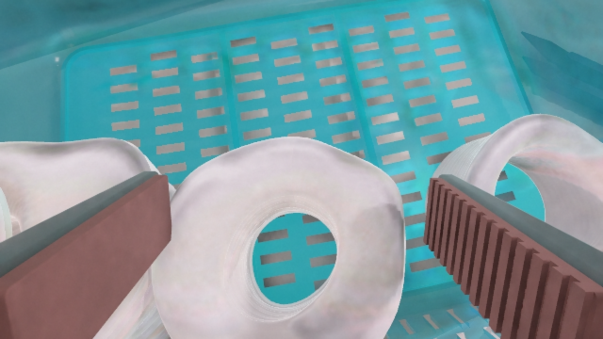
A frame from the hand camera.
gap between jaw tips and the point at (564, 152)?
108 mm
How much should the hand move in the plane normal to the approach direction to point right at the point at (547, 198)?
109 mm to the right / 14 mm down
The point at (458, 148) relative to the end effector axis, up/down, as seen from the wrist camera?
6 mm up
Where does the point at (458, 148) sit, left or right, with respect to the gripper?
right
